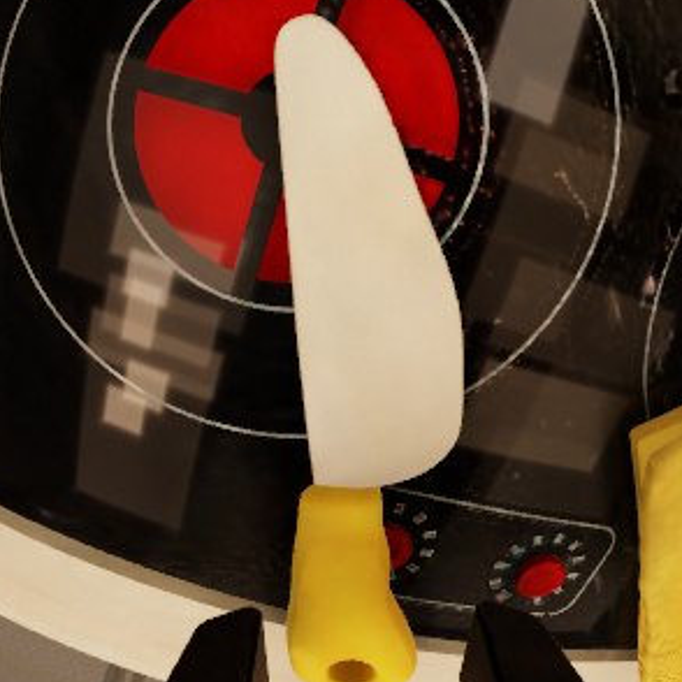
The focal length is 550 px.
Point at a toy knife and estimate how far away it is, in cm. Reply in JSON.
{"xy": [346, 140], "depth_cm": 7.8}
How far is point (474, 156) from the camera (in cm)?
8.2
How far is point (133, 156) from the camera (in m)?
0.082
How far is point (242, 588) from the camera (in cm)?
10.3
